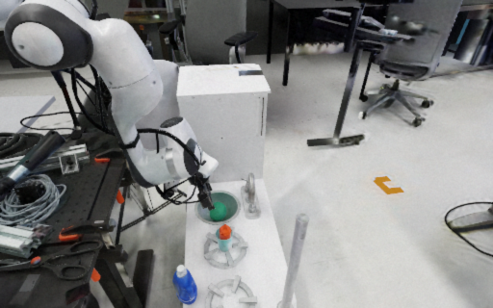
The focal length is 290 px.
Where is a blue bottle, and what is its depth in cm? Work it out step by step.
Position in the image: (189, 296)
Opposite edges: (175, 290), (195, 283)
Size in pixels = sqrt((195 - 175)**2 + (290 - 283)**2) = 21 px
Actual size ~ 5.5 cm
Distance from the camera = focal length * actual size / size in pixels = 290 * 5.5 / 21 = 76.0 cm
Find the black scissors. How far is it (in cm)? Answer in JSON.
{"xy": [58, 271], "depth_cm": 55.6}
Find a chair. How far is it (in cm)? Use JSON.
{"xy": [361, 116], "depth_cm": 242.7}
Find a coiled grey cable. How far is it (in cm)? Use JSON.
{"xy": [10, 197], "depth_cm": 68.0}
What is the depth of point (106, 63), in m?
0.544
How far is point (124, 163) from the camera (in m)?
0.838
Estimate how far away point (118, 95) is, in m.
0.590
